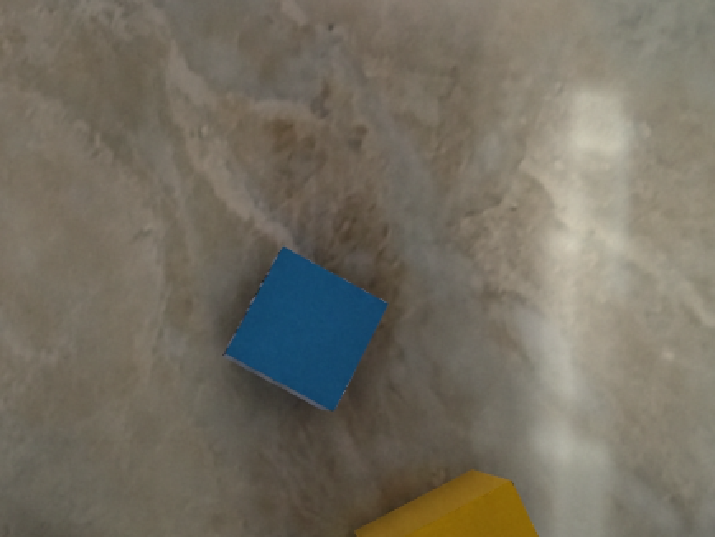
The camera sees the blue toy brick at [320, 348] at a depth of 23.1 cm.
The camera sees point [155, 60] at a depth of 25.8 cm.
The distance from the blue toy brick at [320, 348] to point [384, 345] is 3.3 cm.
Straight-line distance, point [58, 182] to point [9, 30]: 4.7 cm.
